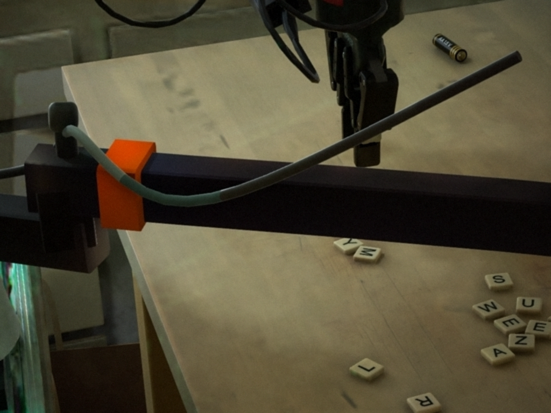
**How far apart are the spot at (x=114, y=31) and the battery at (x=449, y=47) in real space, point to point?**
0.57 m

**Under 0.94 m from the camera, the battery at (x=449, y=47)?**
Nope

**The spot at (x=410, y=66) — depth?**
1.75 m

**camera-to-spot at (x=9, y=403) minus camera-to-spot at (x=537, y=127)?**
-0.31 m

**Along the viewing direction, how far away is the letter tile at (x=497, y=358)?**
1.26 m

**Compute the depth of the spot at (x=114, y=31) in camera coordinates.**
2.19 m

